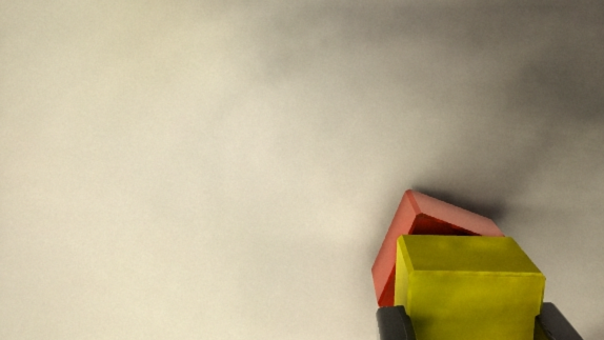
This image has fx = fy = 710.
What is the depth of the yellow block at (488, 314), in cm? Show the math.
Real size ≈ 2.9 cm
Edges: (406, 313), (535, 315)
Apparent size = sqrt((535 - 406)^2 + (315 - 313)^2) = 129 px
Depth = focal length * real size / apparent size = 710 * 2.9 / 129 = 16.0 cm
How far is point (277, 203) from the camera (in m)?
0.216
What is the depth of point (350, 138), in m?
0.210
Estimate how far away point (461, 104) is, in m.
0.208
